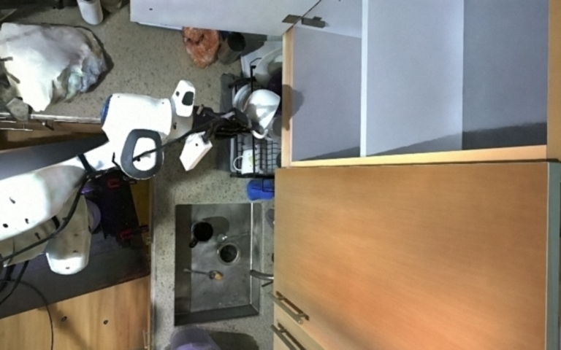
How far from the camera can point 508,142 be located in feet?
2.420

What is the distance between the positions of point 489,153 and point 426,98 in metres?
0.361

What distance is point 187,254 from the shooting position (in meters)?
1.726

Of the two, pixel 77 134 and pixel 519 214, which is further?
pixel 77 134

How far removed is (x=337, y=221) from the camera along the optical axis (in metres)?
0.768

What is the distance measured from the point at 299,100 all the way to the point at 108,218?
92.1cm

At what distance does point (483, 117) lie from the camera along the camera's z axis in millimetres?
789

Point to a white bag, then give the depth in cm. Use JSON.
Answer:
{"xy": [58, 70], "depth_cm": 121.8}

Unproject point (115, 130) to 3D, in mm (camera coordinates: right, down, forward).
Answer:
(-337, -91, 749)

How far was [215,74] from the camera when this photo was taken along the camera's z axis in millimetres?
1617

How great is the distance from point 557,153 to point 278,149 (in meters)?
1.066

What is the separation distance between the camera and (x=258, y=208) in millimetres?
1768

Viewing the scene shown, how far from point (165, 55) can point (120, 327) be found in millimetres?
1698

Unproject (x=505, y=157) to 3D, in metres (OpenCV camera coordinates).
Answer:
(0.275, -0.022, 0.450)

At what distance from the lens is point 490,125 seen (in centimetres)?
77.4

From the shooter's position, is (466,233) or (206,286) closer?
(466,233)

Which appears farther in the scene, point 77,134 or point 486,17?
point 77,134

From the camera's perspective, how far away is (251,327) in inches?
66.43
